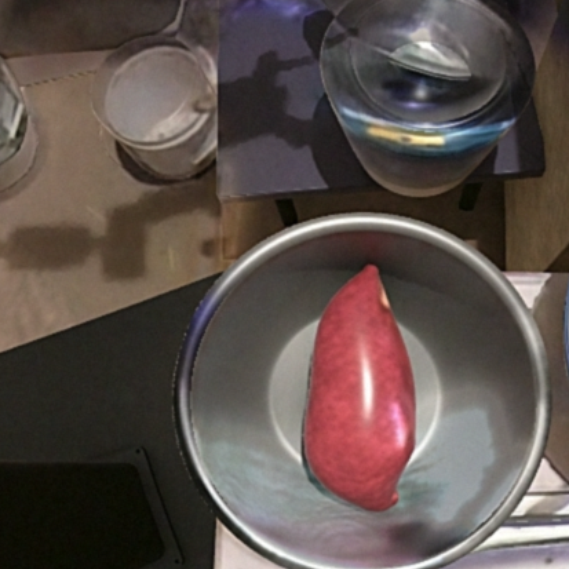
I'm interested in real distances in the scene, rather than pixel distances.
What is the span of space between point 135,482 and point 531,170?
0.709m

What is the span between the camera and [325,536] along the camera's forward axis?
0.253 meters

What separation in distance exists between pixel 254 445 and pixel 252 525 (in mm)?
51

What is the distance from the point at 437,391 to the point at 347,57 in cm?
55.1

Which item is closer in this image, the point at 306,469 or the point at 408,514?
the point at 408,514

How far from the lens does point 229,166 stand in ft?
3.214

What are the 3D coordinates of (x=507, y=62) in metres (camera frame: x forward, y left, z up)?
(0.720, -0.263, 0.257)

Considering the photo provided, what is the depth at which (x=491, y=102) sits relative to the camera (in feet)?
2.317

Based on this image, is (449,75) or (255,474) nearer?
(255,474)

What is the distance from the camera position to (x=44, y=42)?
4.178ft

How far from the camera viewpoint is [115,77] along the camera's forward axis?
3.935ft

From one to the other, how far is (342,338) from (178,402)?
0.220ft

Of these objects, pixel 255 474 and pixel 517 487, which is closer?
pixel 517 487

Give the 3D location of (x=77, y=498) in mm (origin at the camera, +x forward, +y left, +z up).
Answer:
(663, 218, -230)

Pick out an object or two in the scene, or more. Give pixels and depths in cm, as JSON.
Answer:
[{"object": "transparent round bowl", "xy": [426, 117], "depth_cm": 85.3}, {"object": "whitish round container", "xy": [167, 137], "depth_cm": 119.3}, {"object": "red sweet potato", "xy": [340, 434], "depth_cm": 24.7}]

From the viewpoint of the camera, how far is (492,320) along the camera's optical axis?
0.838 ft

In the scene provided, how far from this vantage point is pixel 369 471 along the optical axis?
245 mm

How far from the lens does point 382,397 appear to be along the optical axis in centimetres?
24.7
